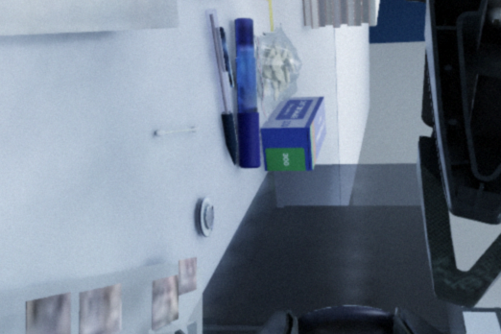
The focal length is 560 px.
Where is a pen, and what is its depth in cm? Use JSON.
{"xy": [221, 83], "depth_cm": 47.0}
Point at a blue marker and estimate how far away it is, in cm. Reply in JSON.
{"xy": [246, 83], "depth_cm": 52.3}
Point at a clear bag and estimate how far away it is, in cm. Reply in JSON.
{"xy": [271, 84], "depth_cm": 61.6}
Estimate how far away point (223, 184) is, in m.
0.498
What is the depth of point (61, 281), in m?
0.256
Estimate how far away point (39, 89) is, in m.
0.240
